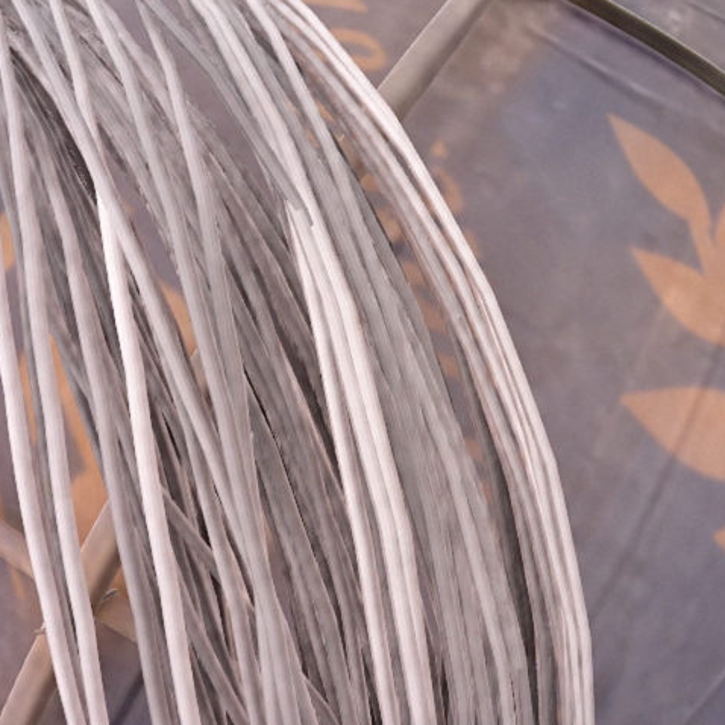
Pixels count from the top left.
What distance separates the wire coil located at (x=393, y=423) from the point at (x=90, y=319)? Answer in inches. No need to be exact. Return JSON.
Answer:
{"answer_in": 1}
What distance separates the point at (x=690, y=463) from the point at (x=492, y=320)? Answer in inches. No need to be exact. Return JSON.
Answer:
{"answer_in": 5}
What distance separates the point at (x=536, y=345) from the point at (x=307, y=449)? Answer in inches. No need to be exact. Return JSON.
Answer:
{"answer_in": 5}
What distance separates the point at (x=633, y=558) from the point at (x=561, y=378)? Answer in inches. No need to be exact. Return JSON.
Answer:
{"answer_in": 2}
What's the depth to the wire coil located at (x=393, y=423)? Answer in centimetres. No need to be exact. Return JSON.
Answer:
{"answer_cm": 5}
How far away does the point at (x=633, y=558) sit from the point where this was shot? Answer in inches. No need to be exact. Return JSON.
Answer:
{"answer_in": 6}
